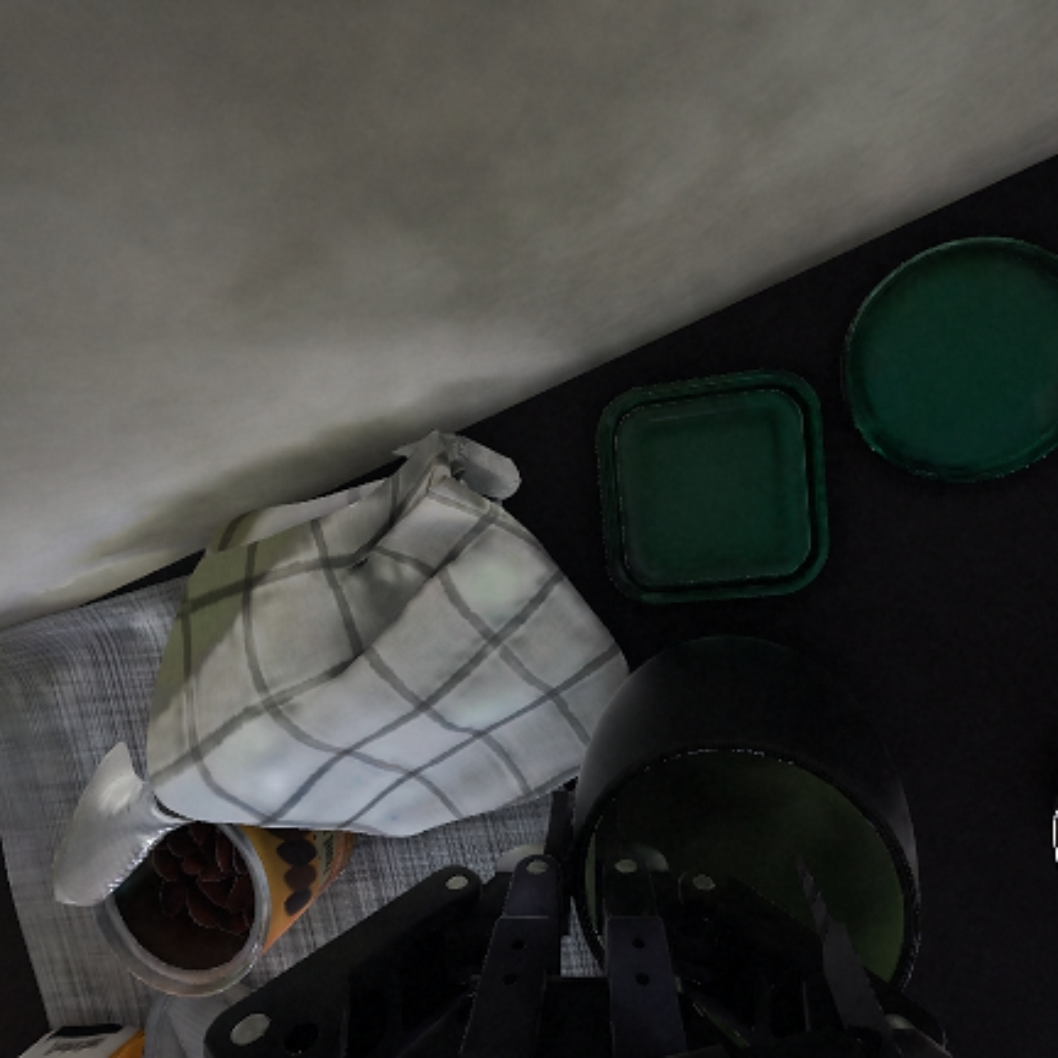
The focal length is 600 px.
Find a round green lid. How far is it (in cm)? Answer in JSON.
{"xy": [961, 351], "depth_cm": 23.2}
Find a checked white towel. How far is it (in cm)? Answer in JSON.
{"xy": [356, 645], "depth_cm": 23.1}
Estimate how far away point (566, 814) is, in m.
0.18
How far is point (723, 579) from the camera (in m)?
0.25
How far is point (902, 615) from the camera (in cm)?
24.5
